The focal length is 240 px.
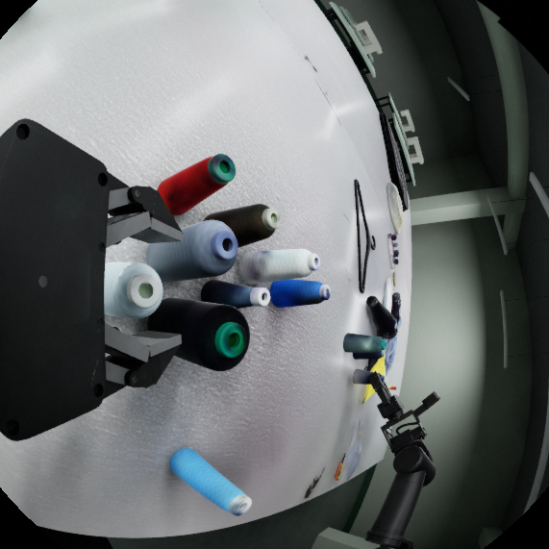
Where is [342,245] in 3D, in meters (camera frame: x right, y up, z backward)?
(0.189, 0.079, -0.652)

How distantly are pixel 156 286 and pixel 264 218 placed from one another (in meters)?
0.138

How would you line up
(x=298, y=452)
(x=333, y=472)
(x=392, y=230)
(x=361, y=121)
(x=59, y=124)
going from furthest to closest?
(x=392, y=230), (x=361, y=121), (x=333, y=472), (x=298, y=452), (x=59, y=124)

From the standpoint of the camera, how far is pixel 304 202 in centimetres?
50.6

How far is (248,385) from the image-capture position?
1.156 ft

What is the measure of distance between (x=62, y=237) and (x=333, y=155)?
744 mm

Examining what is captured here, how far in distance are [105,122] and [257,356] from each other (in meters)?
0.387

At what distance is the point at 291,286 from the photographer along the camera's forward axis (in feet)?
1.250

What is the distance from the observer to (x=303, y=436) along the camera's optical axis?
1.528 feet

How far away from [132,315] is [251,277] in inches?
8.06

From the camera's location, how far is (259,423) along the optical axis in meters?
0.363

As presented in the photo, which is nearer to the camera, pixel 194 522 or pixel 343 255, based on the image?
pixel 194 522

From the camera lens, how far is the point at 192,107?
285 millimetres

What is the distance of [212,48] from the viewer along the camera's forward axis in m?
0.305

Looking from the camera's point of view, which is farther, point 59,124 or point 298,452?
point 298,452

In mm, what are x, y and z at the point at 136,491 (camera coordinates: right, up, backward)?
(-171, -275, -183)

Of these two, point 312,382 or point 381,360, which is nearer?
point 312,382

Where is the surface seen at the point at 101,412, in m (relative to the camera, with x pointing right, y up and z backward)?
(-0.181, -0.148, -0.182)

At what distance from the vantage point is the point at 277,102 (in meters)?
0.453

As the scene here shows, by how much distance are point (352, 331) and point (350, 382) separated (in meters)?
0.162

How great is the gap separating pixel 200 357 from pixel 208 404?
0.531 feet

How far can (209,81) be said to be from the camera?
305mm

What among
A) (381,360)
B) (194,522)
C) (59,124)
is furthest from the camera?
(381,360)
